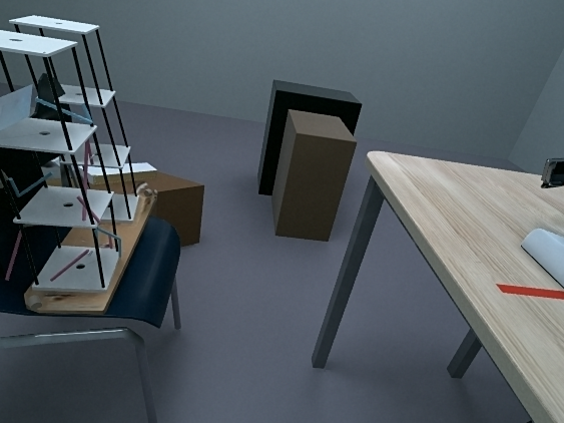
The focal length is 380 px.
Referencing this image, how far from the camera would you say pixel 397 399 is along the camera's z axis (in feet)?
4.02

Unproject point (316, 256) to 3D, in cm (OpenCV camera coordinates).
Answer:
(16.5, 21.7, 183.9)

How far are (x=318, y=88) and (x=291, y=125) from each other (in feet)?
1.70

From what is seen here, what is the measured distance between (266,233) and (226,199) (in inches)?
14.77

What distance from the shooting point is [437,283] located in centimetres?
183.1

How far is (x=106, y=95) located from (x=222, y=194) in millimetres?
1309

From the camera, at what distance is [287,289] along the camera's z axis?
1588 millimetres

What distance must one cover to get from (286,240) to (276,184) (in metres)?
0.35

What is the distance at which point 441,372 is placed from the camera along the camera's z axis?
1357 mm

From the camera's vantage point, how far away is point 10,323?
1190 mm

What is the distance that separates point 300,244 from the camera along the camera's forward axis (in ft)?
6.25

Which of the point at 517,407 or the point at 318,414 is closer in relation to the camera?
the point at 318,414

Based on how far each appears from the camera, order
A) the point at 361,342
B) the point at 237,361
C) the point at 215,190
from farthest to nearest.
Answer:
the point at 215,190 → the point at 361,342 → the point at 237,361

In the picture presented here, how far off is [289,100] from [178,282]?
1120 mm

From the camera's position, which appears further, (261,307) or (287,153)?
(287,153)

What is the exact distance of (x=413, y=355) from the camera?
1401 mm

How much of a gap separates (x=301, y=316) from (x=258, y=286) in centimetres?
22.1

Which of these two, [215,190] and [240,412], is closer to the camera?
[240,412]

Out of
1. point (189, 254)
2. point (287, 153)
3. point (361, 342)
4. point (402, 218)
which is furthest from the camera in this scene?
point (287, 153)

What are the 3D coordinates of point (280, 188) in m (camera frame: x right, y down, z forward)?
(-0.006, -0.115, 1.921)

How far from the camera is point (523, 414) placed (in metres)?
1.27

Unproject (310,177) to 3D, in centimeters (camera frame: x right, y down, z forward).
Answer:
(13.1, -15.8, 177.8)

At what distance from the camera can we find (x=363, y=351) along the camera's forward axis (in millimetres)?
1372
